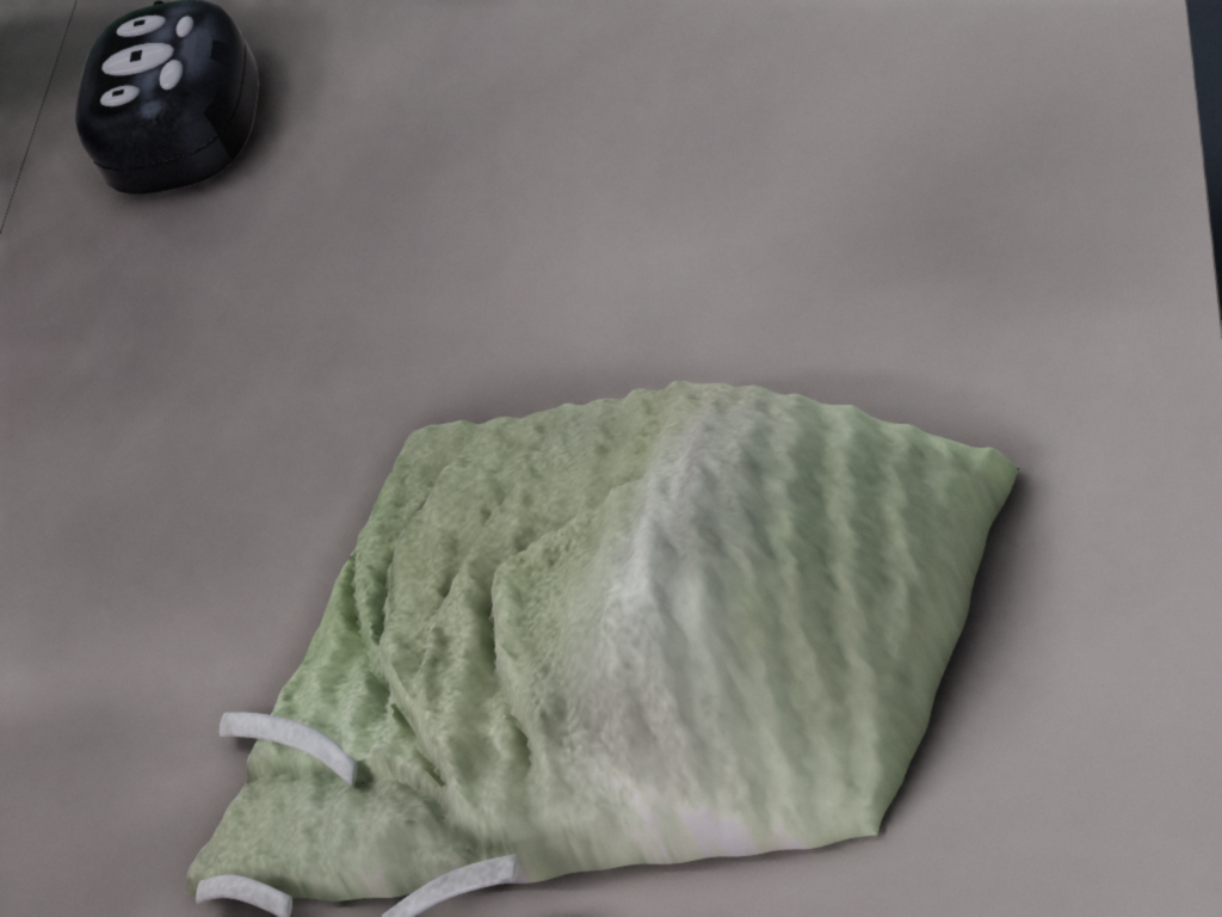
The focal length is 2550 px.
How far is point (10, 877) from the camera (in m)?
0.670
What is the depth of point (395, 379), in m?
0.742
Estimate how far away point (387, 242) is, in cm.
77.8
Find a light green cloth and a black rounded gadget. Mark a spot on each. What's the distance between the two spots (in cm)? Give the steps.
Light green cloth: pixel (695, 609), depth ≈ 59.0 cm
Black rounded gadget: pixel (168, 102), depth ≈ 80.3 cm
Gap in the image plane ≈ 21.6 cm
Depth gap = 80.3 - 59.0 = 21.3 cm
Straight-line distance = √(gap in the image plane² + depth gap²) = √(21.6² + 21.3²) = 30.3 cm
